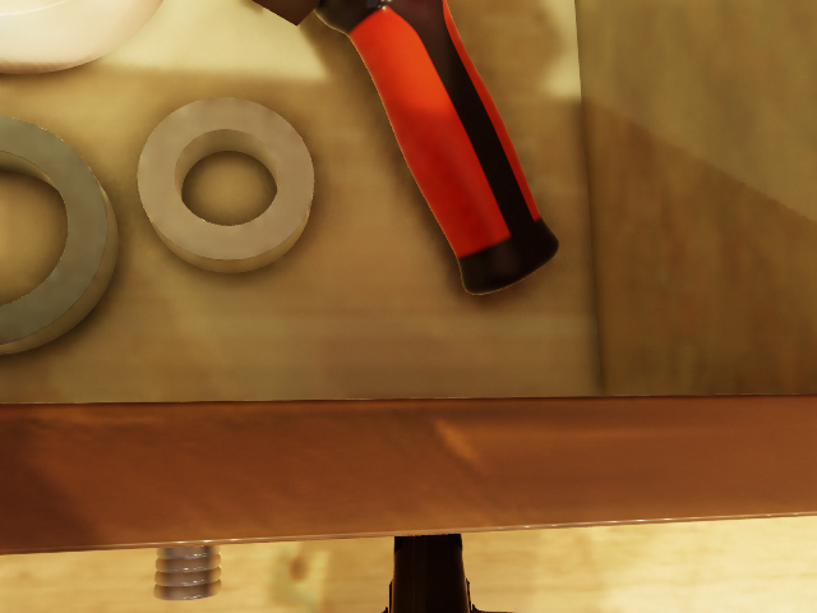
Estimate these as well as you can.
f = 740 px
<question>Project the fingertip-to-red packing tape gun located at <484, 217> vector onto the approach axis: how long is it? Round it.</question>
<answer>13 centimetres</answer>
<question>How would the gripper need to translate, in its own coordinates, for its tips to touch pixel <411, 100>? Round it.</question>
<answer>left: 0 centimetres / up: 7 centimetres / forward: 14 centimetres</answer>
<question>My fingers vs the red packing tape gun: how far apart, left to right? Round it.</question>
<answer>right: 2 centimetres</answer>
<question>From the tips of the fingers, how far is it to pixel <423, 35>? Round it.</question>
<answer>17 centimetres</answer>
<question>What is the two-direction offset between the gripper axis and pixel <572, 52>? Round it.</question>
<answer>right: 6 centimetres / up: 8 centimetres</answer>
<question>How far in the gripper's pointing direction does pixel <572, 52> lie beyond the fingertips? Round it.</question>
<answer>21 centimetres</answer>
